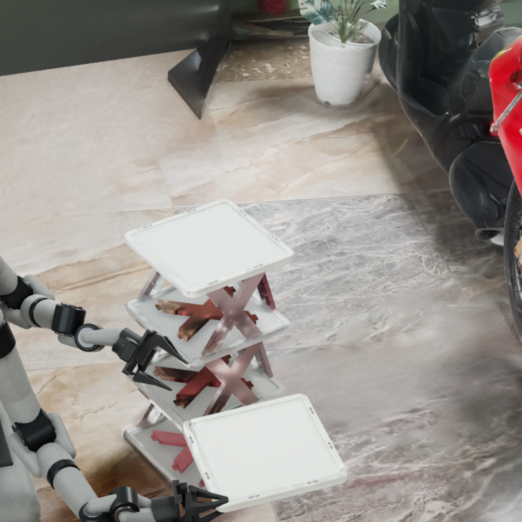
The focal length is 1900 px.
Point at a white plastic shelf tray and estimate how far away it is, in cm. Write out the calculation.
Position in the image: (295, 449)
Edges: (197, 468), (328, 436)
Span in the image = √((328 − 197)² + (468 − 436)²) = 135 px
Physical span ≈ 26.8 cm
Distance = focal length × physical span ÷ span in the image = 1900 × 26.8 ÷ 135 = 377.2 cm
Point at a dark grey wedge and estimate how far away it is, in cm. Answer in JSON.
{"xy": [198, 108], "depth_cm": 566.9}
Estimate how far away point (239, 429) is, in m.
3.791
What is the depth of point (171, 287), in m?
4.266
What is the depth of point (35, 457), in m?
3.767
